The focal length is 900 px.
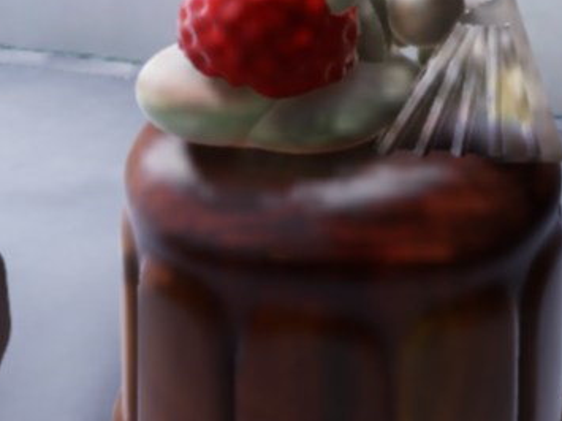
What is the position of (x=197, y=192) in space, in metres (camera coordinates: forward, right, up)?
(0.090, -0.008, 0.002)

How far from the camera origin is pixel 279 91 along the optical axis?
0.289 ft

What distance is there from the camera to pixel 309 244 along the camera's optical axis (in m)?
0.083

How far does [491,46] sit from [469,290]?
0.084 feet

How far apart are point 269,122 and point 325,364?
0.024 metres

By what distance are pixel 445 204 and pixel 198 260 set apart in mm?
25

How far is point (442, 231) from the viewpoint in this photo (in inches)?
3.31

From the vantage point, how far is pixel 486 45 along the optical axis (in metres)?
0.093

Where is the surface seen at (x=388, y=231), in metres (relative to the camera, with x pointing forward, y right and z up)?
(0.083, 0.010, -0.002)

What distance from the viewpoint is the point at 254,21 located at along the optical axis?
0.085m

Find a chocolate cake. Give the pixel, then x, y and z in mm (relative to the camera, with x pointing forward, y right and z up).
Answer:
(292, 268), at (83, 1, -5)

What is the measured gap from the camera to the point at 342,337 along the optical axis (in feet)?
0.278

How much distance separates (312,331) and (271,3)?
3.1 cm

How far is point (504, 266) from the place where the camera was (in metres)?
0.089

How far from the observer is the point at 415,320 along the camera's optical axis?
0.280 ft
